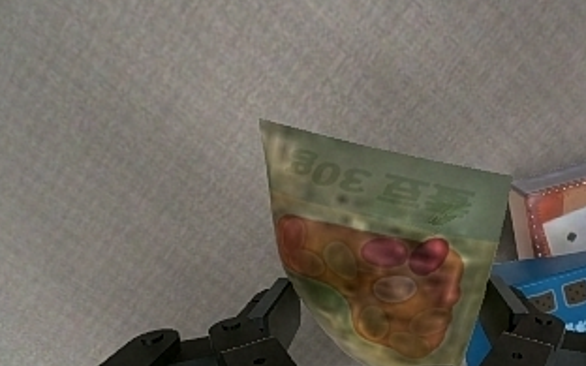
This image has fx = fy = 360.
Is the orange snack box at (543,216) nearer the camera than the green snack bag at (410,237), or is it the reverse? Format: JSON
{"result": "green snack bag"}
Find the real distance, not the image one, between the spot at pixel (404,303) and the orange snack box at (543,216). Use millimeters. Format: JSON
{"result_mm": 123}
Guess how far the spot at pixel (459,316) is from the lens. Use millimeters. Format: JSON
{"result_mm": 117}
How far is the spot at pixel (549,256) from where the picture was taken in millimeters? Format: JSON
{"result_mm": 175}
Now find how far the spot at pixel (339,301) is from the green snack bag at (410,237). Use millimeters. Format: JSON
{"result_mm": 36}
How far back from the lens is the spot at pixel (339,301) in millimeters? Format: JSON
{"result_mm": 128}
